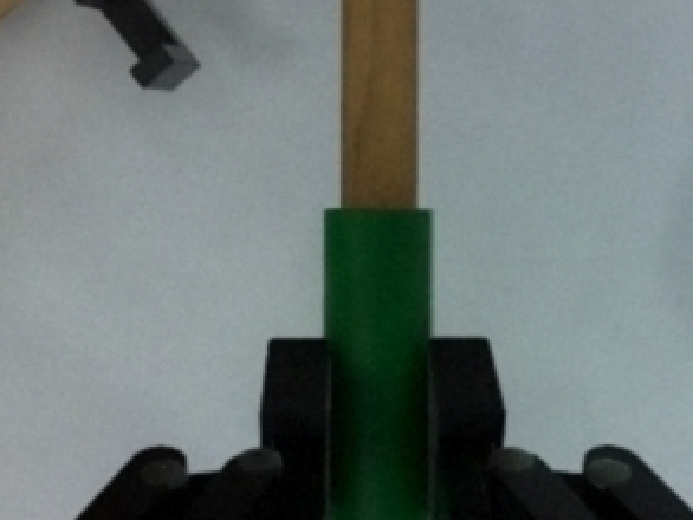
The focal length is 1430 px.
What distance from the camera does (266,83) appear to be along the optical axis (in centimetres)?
29.6

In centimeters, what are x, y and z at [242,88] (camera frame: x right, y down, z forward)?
(-2.1, -3.5, 29.7)

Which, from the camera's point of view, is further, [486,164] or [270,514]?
[486,164]

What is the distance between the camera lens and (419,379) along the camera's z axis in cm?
17.3

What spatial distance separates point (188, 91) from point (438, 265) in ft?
0.210

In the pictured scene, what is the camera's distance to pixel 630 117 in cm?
27.9

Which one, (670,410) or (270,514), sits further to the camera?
(670,410)

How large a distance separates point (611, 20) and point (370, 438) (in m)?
0.136

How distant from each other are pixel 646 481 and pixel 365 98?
0.185 ft

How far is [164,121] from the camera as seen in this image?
11.88 inches

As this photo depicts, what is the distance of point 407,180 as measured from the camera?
0.569 ft

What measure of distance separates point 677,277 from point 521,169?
3.7cm

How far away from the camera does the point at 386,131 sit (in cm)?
17.2

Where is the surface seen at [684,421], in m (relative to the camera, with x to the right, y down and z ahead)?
(0.067, 0.032, 0.282)

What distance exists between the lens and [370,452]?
172 mm

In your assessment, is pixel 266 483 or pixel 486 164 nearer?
pixel 266 483

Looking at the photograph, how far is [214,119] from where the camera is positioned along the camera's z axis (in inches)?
11.78
